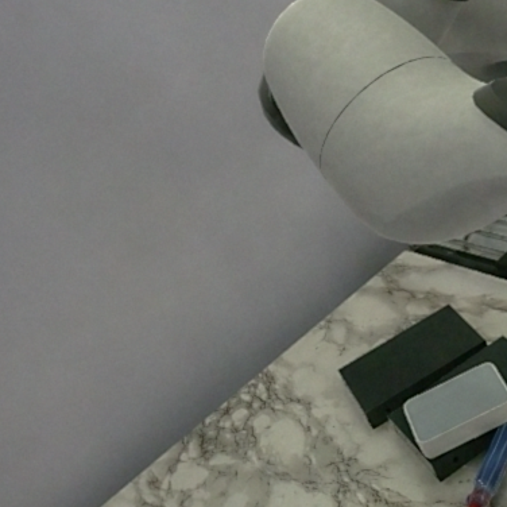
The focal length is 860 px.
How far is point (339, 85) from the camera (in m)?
0.510
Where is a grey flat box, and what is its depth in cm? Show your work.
Position in the image: (476, 393)
Endpoints: (414, 432), (506, 386)
Span in pixels = sqrt((506 - 414)**2 + (432 - 386)**2) = 103 px
Real span ~ 10.3 cm
Distance from the camera = focal length * real span / span in pixels = 860 * 10.3 / 103 = 86.0 cm
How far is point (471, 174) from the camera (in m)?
0.452
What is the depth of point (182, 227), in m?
1.104
